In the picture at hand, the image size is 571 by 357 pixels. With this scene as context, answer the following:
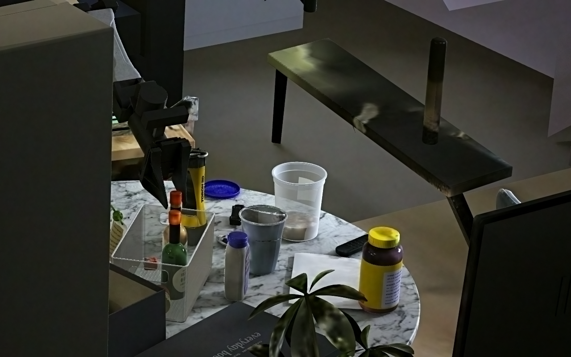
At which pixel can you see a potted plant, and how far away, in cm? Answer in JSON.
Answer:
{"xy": [301, 324], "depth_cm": 374.9}

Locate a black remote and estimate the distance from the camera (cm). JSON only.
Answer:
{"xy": [347, 251], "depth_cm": 460.4}

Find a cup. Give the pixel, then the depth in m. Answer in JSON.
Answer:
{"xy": [260, 242], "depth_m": 4.480}

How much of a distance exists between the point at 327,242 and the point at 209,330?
528 millimetres

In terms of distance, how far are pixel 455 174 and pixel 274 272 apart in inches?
54.31

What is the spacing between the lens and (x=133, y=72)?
14.923ft

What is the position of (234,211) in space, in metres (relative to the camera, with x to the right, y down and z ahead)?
(-0.108, 0.071, 4.748)

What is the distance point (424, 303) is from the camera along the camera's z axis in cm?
602.4

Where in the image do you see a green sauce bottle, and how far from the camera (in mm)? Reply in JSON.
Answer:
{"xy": [175, 252], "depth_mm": 4354}

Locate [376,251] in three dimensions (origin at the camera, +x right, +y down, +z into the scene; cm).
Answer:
(17.6, 14.3, 434.1)

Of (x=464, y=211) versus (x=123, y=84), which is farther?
(x=464, y=211)

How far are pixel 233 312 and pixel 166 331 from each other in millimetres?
133

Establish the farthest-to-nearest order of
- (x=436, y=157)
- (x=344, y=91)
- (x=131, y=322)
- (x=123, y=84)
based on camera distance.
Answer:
(x=344, y=91)
(x=436, y=157)
(x=123, y=84)
(x=131, y=322)

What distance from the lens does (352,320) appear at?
3.782m

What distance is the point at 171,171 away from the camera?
4485 millimetres

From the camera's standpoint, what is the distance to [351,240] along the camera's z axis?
4.654 m

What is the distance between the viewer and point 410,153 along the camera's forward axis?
5.926 meters

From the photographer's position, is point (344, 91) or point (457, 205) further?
point (344, 91)

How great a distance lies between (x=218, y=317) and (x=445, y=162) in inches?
68.00

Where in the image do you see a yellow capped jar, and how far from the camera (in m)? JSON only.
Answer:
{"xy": [379, 270], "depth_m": 4.347}

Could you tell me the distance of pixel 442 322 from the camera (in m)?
5.929

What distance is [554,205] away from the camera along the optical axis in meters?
3.800

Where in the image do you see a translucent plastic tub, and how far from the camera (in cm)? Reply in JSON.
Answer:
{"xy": [297, 194], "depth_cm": 461.8}
